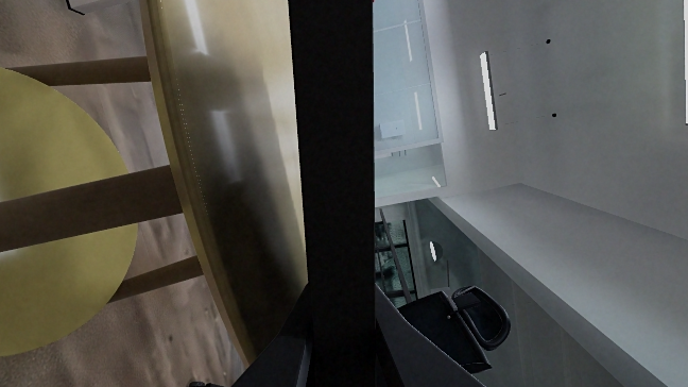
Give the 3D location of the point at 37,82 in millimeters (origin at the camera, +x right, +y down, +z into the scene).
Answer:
(-488, -176, 472)

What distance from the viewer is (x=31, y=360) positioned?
65.1 centimetres

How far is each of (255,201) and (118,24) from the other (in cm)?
135.9

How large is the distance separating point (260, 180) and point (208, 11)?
87 millimetres

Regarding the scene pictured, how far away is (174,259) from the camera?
118.5cm

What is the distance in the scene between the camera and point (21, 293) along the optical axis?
404 millimetres

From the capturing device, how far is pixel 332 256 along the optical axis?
6.8 centimetres

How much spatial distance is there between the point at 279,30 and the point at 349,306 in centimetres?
32.3

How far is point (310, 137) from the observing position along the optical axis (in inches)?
2.39

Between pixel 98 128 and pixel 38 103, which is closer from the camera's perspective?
pixel 38 103

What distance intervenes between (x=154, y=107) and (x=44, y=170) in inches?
34.40

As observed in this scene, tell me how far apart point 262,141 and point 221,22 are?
0.222 ft

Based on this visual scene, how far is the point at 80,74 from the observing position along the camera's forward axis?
0.49 m

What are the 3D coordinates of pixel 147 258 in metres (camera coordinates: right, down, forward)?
(-0.675, 0.221, 1.041)

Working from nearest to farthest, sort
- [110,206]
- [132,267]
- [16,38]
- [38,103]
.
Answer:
[110,206]
[38,103]
[16,38]
[132,267]

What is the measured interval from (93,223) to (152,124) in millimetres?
1141

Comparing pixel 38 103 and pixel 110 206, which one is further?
pixel 38 103

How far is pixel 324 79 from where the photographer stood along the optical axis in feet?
0.19

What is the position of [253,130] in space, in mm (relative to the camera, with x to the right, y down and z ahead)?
(-54, -37, 180)

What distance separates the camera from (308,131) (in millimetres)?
60

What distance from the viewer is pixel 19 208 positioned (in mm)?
227

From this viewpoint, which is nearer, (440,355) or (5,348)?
(440,355)

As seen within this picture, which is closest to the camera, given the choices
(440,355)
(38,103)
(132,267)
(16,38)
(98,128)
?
(440,355)
